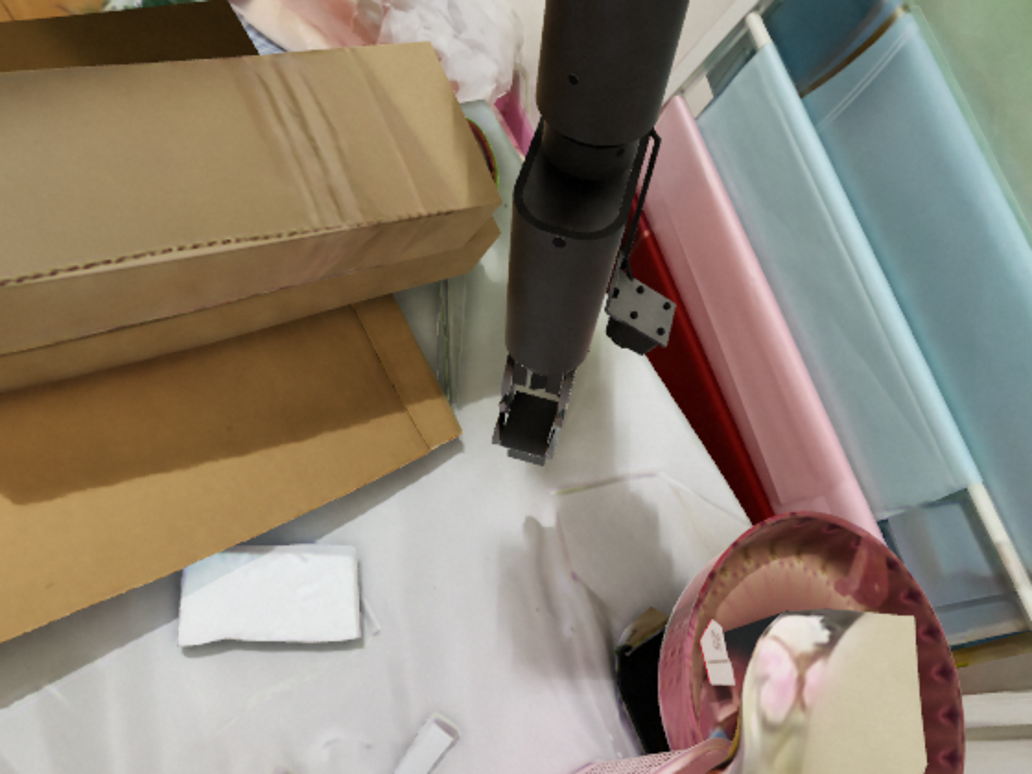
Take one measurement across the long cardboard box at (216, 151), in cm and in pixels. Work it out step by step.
True size ≈ 11.6 cm
Edge pixels: (210, 59), (228, 301)
Apparent size = sqrt((228 - 210)^2 + (301 - 59)^2) = 243 px
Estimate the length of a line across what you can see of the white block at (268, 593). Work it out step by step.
True size ≈ 9.5 cm
Edge pixels: (181, 596), (359, 591)
Apparent size = sqrt((359 - 181)^2 + (596 - 591)^2) = 178 px
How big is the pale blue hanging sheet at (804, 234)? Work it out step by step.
True size ≈ 52.2 cm
Edge pixels: (733, 81), (929, 502)
Apparent size = sqrt((929 - 733)^2 + (502 - 81)^2) = 464 px
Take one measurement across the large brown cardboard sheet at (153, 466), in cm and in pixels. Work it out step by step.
True size ≈ 11.3 cm
Edge pixels: (113, 368), (193, 563)
Apparent size = sqrt((193 - 113)^2 + (563 - 368)^2) = 211 px
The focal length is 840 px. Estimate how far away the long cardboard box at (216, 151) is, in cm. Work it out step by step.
Depth = focal length * true size / apparent size = 840 * 11.6 / 243 = 40.1 cm
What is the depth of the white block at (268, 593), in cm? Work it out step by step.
Depth = focal length * true size / apparent size = 840 * 9.5 / 178 = 44.8 cm
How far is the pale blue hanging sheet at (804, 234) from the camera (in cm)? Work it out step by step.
Depth = focal length * true size / apparent size = 840 * 52.2 / 464 = 94.5 cm
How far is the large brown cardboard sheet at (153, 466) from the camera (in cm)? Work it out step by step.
Depth = focal length * true size / apparent size = 840 * 11.3 / 211 = 45.0 cm
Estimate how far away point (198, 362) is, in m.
0.469
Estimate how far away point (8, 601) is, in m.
0.384
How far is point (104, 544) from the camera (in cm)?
41.3
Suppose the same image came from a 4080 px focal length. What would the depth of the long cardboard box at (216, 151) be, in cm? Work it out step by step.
Depth = focal length * true size / apparent size = 4080 * 11.6 / 243 = 194.8 cm
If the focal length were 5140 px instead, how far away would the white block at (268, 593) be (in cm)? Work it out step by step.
Depth = focal length * true size / apparent size = 5140 * 9.5 / 178 = 274.3 cm
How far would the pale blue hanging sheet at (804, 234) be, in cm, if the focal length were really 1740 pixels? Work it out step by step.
Depth = focal length * true size / apparent size = 1740 * 52.2 / 464 = 195.8 cm
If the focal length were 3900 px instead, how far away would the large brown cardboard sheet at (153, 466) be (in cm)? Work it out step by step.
Depth = focal length * true size / apparent size = 3900 * 11.3 / 211 = 208.9 cm
